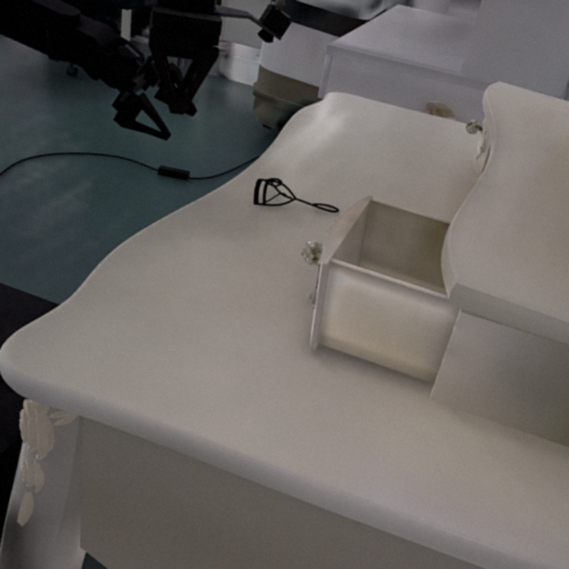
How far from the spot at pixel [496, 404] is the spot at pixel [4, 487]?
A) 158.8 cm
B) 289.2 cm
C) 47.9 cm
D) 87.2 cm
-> D
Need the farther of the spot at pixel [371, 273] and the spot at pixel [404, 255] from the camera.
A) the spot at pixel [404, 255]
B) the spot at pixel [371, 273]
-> A
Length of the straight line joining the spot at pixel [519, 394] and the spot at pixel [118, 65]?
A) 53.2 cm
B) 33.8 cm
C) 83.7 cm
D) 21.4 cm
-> C
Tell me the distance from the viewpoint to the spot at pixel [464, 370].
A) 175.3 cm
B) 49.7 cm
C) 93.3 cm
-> B
